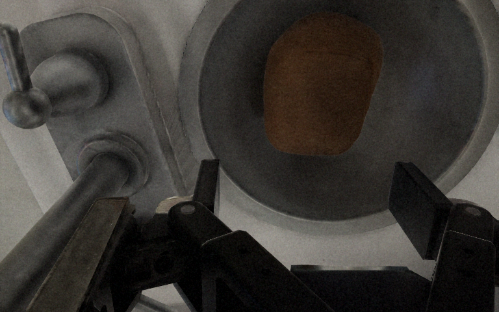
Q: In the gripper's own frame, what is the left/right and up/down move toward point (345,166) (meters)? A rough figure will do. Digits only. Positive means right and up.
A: 0.04, -0.04
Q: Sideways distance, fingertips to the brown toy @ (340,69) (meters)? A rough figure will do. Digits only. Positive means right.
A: 0.02
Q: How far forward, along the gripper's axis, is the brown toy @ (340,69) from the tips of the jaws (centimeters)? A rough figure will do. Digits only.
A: 3
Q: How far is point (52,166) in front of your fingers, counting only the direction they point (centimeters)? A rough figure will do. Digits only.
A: 7
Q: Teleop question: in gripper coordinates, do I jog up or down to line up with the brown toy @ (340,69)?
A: up
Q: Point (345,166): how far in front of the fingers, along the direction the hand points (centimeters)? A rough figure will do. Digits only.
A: 9
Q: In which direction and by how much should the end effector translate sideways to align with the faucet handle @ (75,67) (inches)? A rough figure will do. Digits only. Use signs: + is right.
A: -4
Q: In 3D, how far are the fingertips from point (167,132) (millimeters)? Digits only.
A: 88
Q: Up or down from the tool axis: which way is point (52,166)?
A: down
